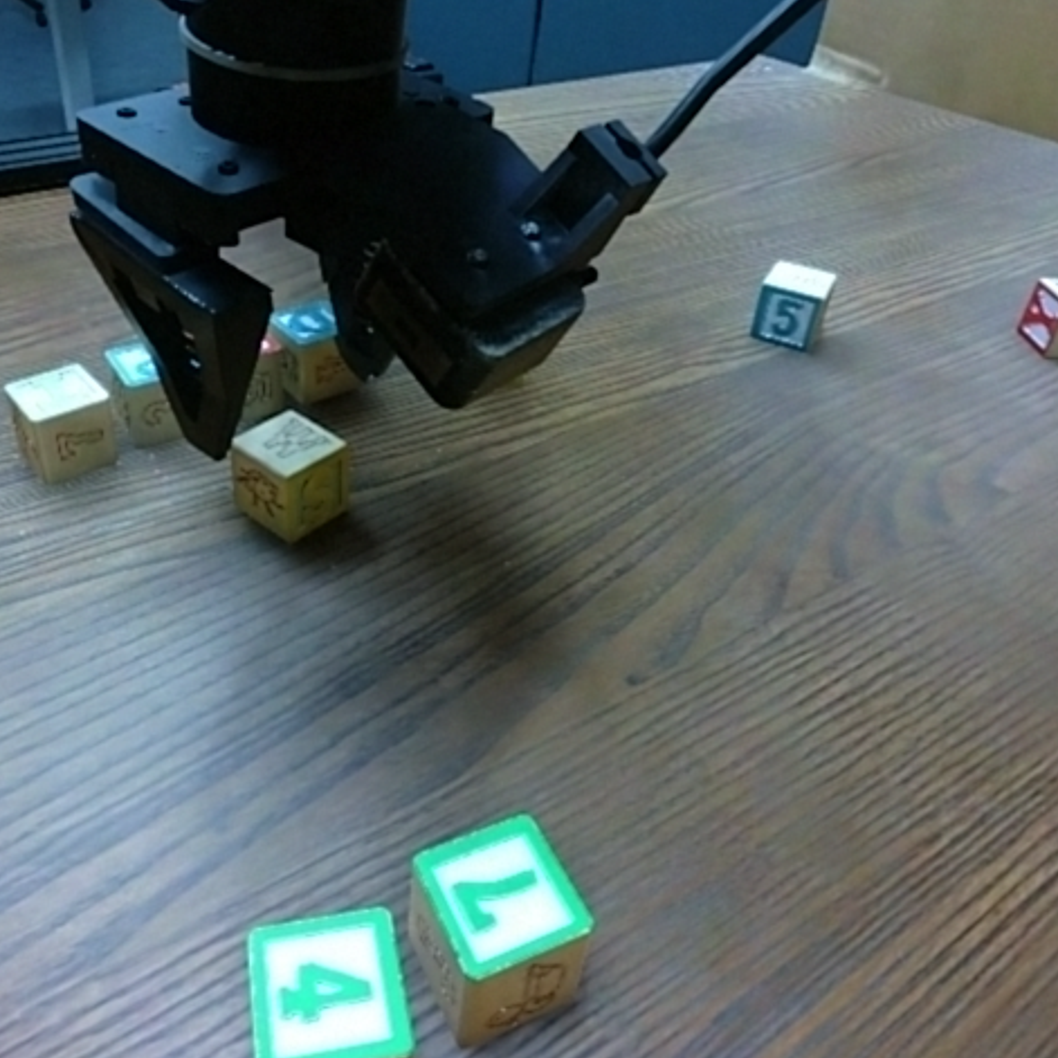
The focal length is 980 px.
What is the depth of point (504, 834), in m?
0.22
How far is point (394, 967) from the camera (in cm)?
19.5
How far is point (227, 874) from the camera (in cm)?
24.2
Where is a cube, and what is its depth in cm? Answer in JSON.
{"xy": [279, 454], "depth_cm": 33.7}
